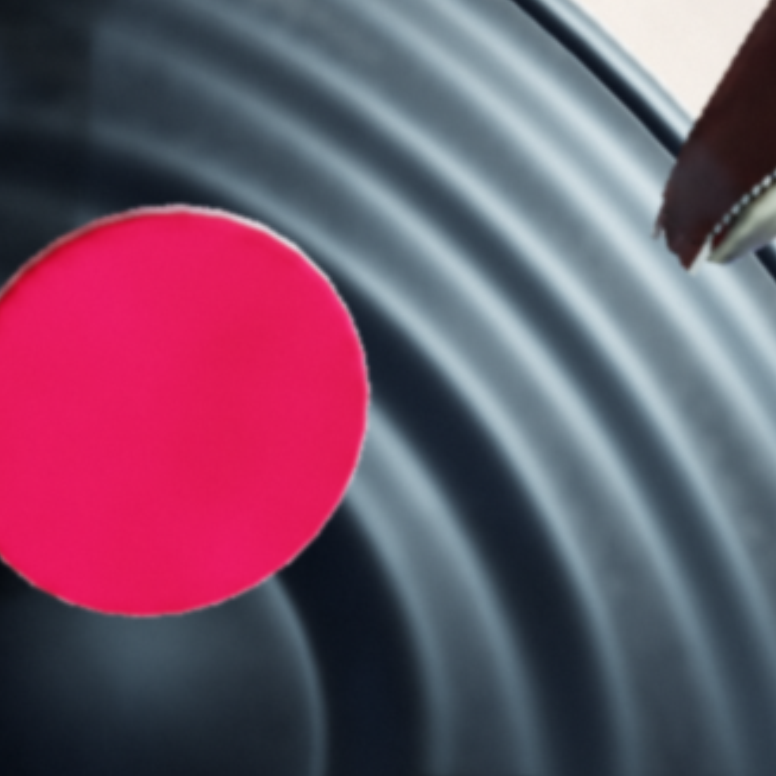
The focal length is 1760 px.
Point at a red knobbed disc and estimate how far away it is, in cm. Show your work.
Location: (221, 430)
Edge pixels: (7, 562), (310, 258)
Span in pixels = √((310 − 7)² + (562 − 258)²) = 429 px
True span ≈ 4.2 cm
Distance from the camera = focal length × true span / span in pixels = 1760 × 4.2 / 429 = 17.2 cm
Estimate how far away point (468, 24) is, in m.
0.27
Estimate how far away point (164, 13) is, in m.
0.25
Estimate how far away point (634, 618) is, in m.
0.24
